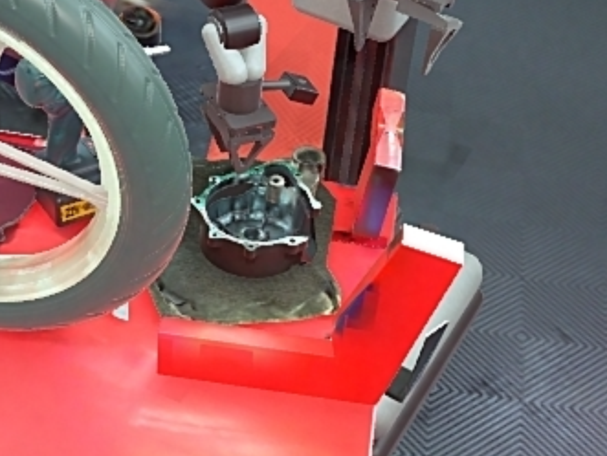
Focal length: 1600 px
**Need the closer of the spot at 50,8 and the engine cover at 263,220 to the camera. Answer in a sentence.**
It's the spot at 50,8.

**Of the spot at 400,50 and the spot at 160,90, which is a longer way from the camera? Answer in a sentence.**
The spot at 400,50, it's more distant.

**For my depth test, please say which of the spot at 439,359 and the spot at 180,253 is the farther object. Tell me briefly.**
Probably the spot at 439,359.

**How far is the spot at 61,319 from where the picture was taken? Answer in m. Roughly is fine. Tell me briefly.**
Looks like 1.9 meters.

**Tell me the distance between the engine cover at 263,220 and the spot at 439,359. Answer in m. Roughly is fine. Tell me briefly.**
~0.7 meters

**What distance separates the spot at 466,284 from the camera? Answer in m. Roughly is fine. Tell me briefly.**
Approximately 2.9 meters.

